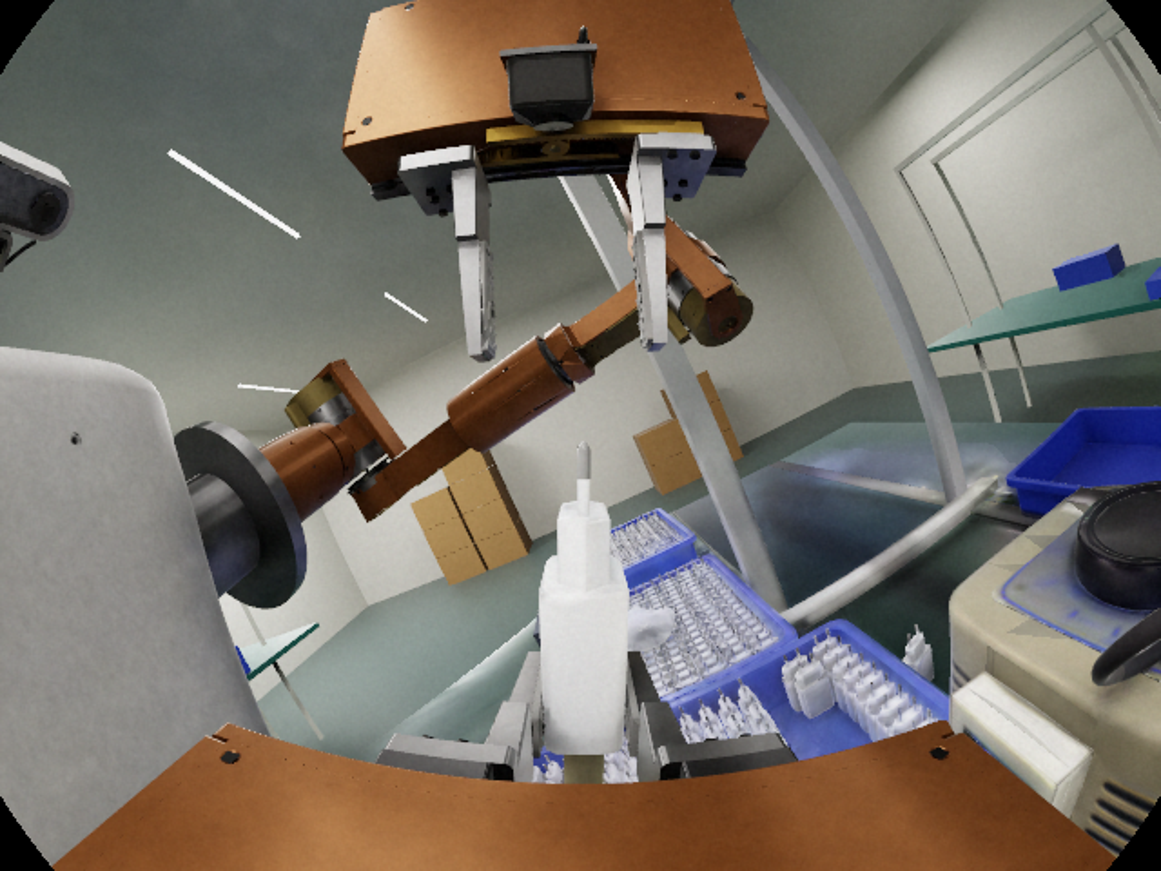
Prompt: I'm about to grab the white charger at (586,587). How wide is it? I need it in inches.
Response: 0.9 inches

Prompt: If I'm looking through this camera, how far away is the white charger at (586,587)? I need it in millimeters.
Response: 118 millimeters

